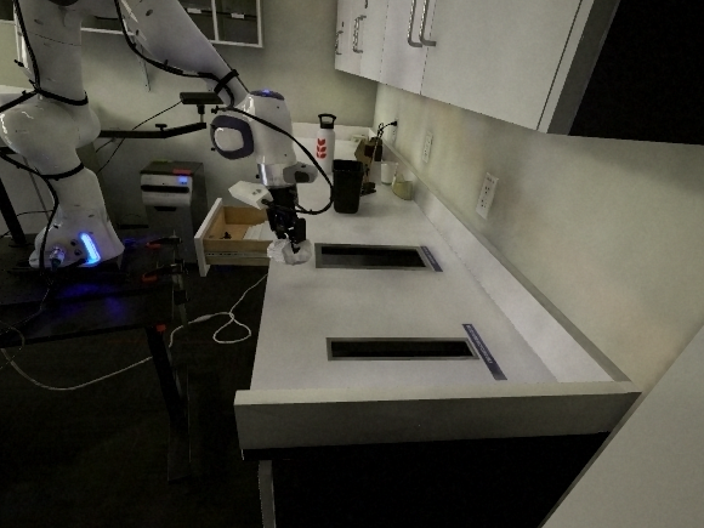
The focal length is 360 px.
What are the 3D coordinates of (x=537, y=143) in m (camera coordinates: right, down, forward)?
(0.428, -0.271, 0.861)

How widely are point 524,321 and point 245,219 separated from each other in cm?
124.6

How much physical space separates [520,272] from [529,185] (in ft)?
0.684

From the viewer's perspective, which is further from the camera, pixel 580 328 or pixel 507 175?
pixel 507 175

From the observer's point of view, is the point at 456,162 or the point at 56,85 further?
the point at 456,162

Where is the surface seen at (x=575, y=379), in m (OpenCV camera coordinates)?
(0.417, 0.219, 0.652)

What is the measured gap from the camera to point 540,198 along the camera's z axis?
0.834 m

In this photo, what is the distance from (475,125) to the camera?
1.170 metres

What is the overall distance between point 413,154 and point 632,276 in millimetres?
1330

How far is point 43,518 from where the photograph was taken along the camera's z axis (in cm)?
110.2

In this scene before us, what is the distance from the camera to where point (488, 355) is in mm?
749

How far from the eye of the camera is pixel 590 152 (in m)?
0.702

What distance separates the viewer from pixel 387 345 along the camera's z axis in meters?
0.781

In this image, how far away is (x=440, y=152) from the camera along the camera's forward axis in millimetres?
1453

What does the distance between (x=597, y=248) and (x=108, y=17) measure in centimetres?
109.7

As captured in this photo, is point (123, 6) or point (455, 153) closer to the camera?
point (123, 6)

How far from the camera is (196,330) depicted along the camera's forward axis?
2.015 metres
